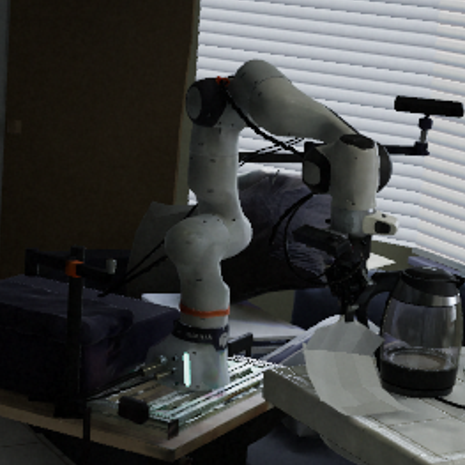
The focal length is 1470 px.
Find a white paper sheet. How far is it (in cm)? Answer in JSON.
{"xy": [343, 377], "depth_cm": 286.9}
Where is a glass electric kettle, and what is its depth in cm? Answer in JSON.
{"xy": [434, 336], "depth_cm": 283.8}
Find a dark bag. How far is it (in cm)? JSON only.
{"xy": [29, 315], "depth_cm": 324.1}
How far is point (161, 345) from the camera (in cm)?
333.7
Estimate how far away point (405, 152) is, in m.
3.698
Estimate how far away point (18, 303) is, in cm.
330.3
